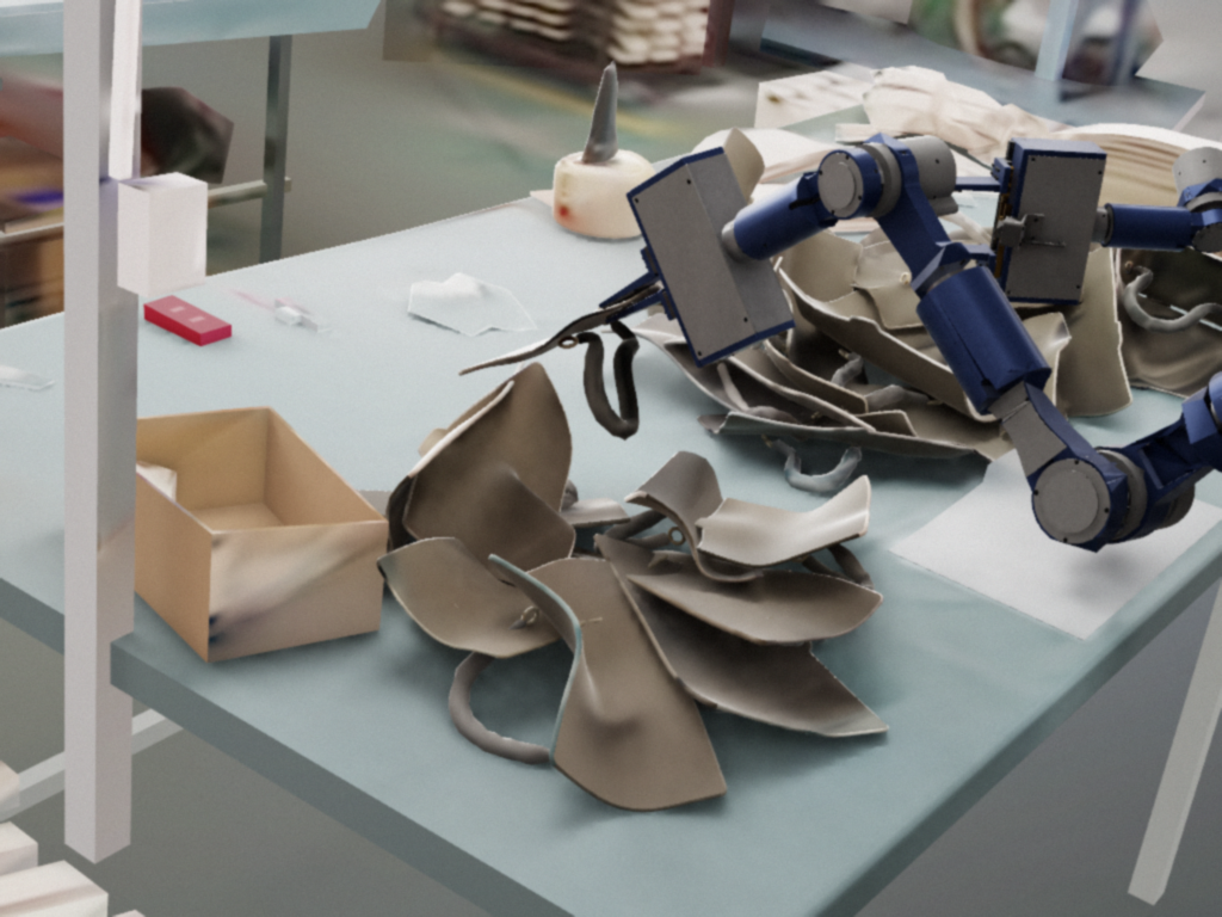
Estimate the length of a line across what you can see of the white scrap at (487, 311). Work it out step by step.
Actual size ≈ 16.4 cm
Opposite edges: (412, 284), (534, 329)
Size in the image = √((534 − 412)² + (329 − 284)²) = 130 px
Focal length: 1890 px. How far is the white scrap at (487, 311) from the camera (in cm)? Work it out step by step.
Depth = focal length × actual size / size in the image = 1890 × 16.4 / 130 = 238.4 cm
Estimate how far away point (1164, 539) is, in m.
2.023
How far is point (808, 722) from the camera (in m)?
1.570
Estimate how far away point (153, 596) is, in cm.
163.8
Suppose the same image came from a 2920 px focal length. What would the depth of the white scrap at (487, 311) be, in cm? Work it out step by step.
Depth = focal length × actual size / size in the image = 2920 × 16.4 / 130 = 368.4 cm
